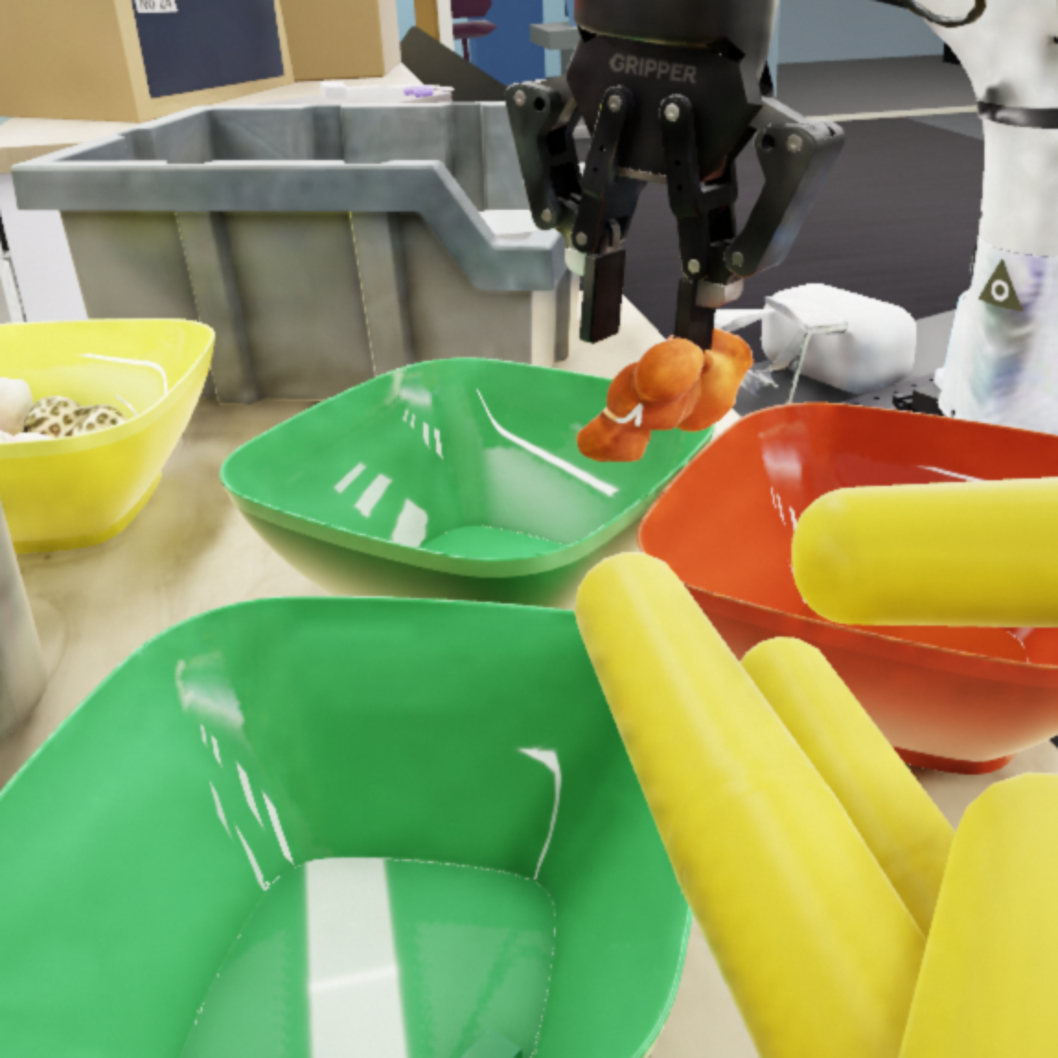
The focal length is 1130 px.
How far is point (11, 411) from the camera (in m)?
0.677
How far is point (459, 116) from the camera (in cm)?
94.2
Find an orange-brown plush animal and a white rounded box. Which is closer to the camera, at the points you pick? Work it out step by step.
Orange-brown plush animal: pixel (639, 391), depth ~ 44.0 cm
White rounded box: pixel (858, 363), depth ~ 105.9 cm
Comparison: 44.0 < 105.9
Answer: orange-brown plush animal
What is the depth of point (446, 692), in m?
0.408
